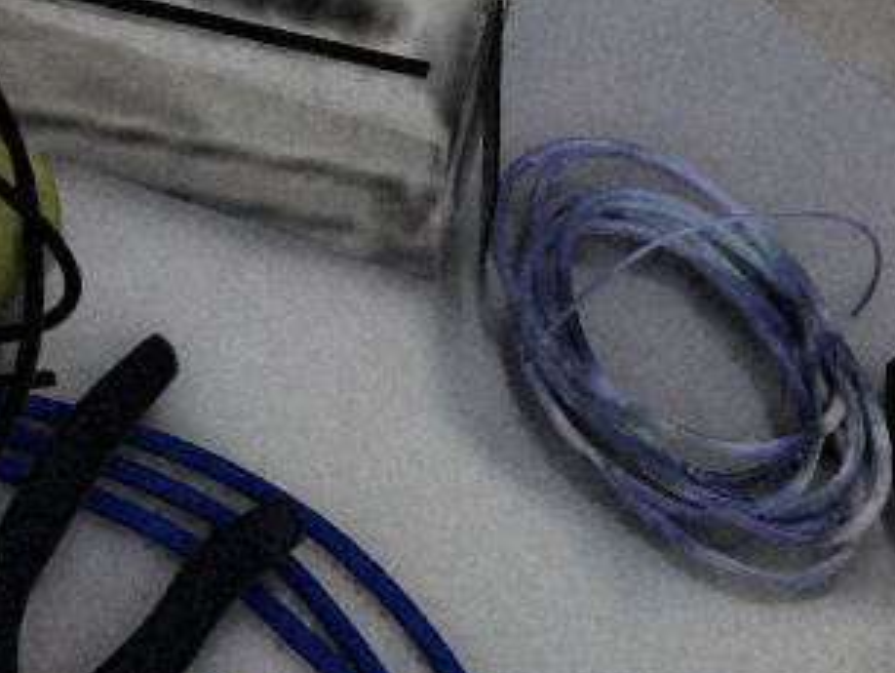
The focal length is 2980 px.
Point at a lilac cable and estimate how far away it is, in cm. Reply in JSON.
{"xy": [703, 495], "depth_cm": 73.1}
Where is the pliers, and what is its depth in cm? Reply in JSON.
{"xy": [150, 662], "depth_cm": 67.2}
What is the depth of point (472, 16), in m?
0.80
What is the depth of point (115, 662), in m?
0.67
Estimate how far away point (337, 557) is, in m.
0.72
